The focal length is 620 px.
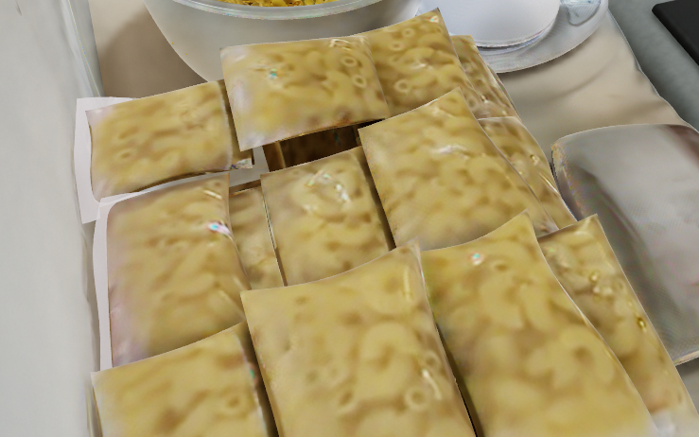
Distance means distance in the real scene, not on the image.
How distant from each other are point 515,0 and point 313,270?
12.00 inches

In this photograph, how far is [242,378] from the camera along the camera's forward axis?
175mm

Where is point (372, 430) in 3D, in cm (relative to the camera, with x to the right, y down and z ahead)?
(0.6, 5.3, 15.5)

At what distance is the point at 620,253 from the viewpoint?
1.084ft

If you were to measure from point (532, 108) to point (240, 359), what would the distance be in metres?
0.308

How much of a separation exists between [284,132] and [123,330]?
0.303 feet

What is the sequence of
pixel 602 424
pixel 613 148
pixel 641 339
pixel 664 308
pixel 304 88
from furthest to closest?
pixel 613 148 → pixel 664 308 → pixel 304 88 → pixel 641 339 → pixel 602 424

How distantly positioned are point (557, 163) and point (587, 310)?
19.7 cm

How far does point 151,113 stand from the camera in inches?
9.84

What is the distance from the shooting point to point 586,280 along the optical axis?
7.81 inches

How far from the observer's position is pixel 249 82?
24.5cm

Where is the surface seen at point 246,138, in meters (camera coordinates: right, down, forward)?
(-0.039, -0.030, 0.235)

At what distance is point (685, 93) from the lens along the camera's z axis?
1.698 feet

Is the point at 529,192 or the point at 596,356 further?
the point at 529,192

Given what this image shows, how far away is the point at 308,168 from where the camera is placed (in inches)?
9.49

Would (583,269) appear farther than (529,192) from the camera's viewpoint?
No

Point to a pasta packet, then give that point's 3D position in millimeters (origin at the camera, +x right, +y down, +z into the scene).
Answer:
(327,80), at (-9, -55, 249)

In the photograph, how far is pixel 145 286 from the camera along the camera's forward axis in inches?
8.15
